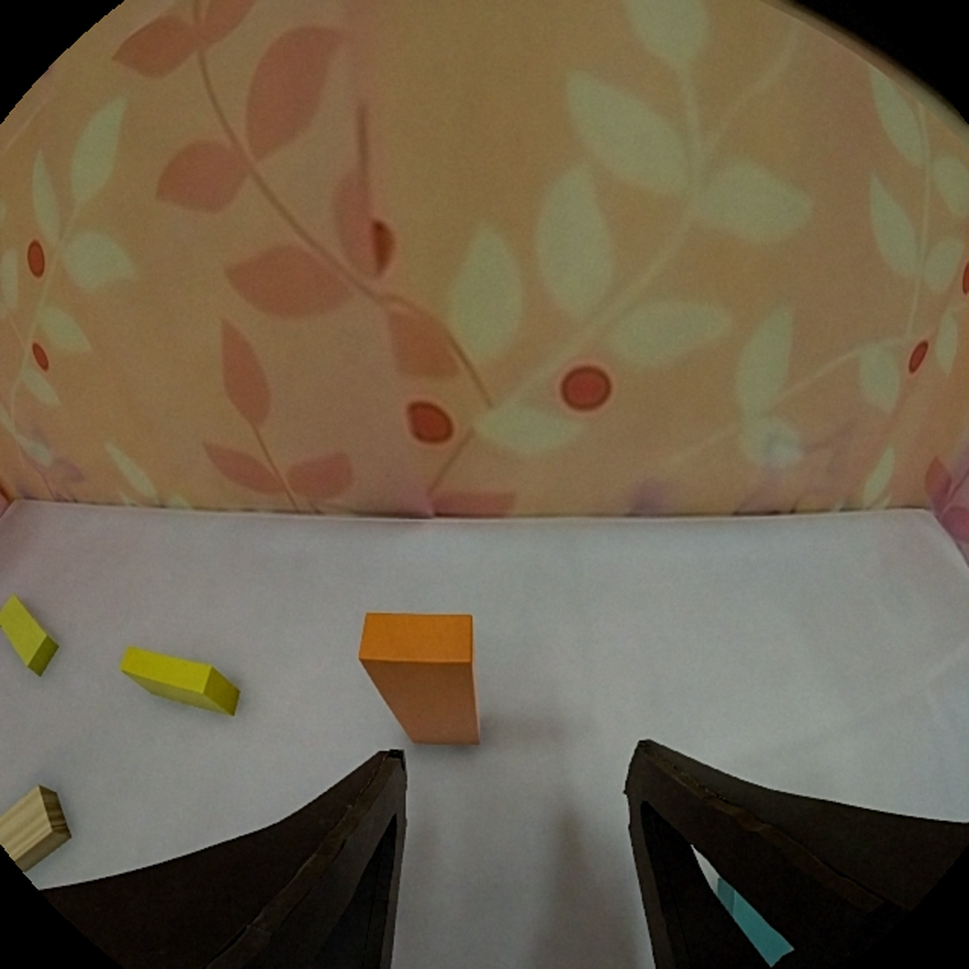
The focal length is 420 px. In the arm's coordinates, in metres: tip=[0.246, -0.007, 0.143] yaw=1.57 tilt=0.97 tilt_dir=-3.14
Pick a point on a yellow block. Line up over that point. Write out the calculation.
Yellow block: pixel (199, 688)
Going straight down, the gripper lands at: (504, 808)
Gap right in the picture ≈ -0.130 m
Gap up in the picture ≈ 0.030 m
Picture right, in the arm's axes = (cos(yaw), sin(yaw)) = (cos(1.57), sin(1.57)) = (0.001, 1.000)
Picture up, in the arm's axes = (-sin(yaw), cos(yaw)) = (-1.000, 0.001)
Move = gap right × picture right + gap up × picture up = -0.130 × (0.001, 1.000) + 0.030 × (-1.000, 0.001) = (-0.030, -0.130) m
Target = tip + move = (0.246, -0.007) + (-0.030, -0.130) = (0.216, -0.137) m
Distance to move = √((-0.030)² + (-0.130)²) = 0.133 m
Lined up before moving (within 0.02 m)? 0.133 ≥ 0.02, so no
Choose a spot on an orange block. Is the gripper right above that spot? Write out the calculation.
Orange block: pixel (430, 710)
Going straight down, the gripper lands at: (504, 808)
Gap right in the picture ≈ -0.024 m
Gap up in the picture ≈ 0.028 m
Picture right, in the arm's axes = (cos(yaw), sin(yaw)) = (cos(1.57), sin(1.57)) = (0.001, 1.000)
Picture up, in the arm's axes = (-sin(yaw), cos(yaw)) = (-1.000, 0.001)
Move = gap right × picture right + gap up × picture up = -0.024 × (0.001, 1.000) + 0.028 × (-1.000, 0.001) = (-0.028, -0.024) m
Target = tip + move = (0.246, -0.007) + (-0.028, -0.024) = (0.218, -0.031) m
Distance to move = √((-0.028)² + (-0.024)²) = 0.037 m
Lined up (within 0.02 m)? 0.037 ≥ 0.02, so no
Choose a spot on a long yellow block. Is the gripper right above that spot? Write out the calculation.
Long yellow block: pixel (44, 651)
Going straight down, the gripper lands at: (504, 808)
Gap right in the picture ≈ -0.296 m
Gap up in the picture ≈ 0.024 m
Picture right, in the arm's axes = (cos(yaw), sin(yaw)) = (cos(1.57), sin(1.57)) = (0.001, 1.000)
Picture up, in the arm's axes = (-sin(yaw), cos(yaw)) = (-1.000, 0.001)
Move = gap right × picture right + gap up × picture up = -0.296 × (0.001, 1.000) + 0.024 × (-1.000, 0.001) = (-0.024, -0.296) m
Target = tip + move = (0.246, -0.007) + (-0.024, -0.296) = (0.222, -0.303) m
Distance to move = √((-0.024)² + (-0.296)²) = 0.297 m
Lined up (within 0.02 m)? 0.297 ≥ 0.02, so no
